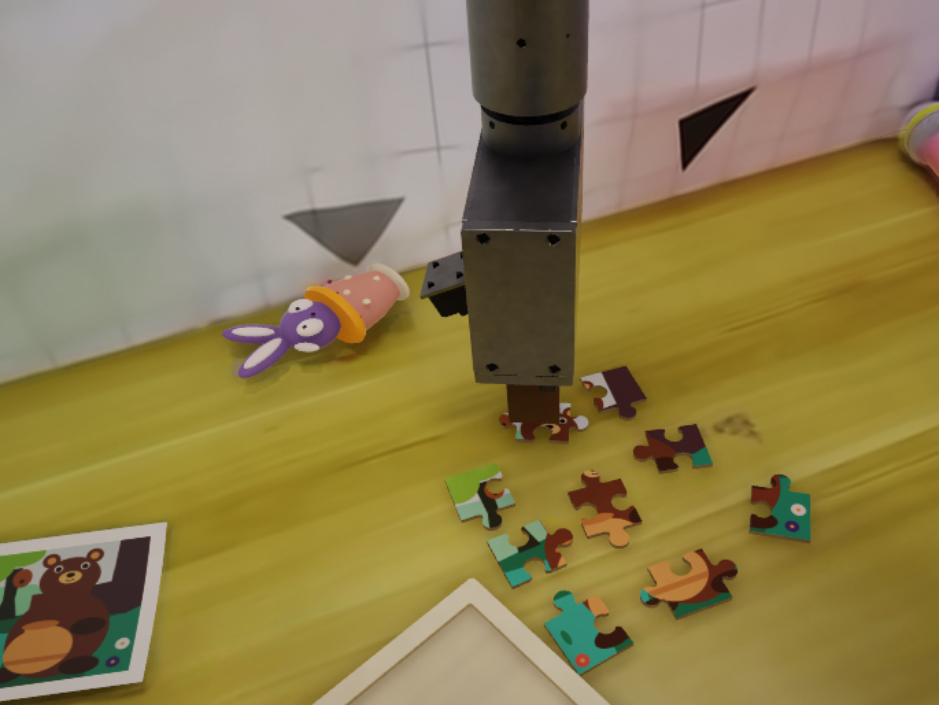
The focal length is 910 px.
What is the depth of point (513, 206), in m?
0.352
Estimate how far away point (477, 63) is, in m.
0.358
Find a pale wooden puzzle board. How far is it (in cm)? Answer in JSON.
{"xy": [498, 696], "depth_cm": 38.8}
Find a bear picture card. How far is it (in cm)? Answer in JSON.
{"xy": [89, 617], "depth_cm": 42.5}
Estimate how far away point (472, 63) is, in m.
0.363
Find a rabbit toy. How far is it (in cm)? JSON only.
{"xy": [303, 329], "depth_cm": 53.1}
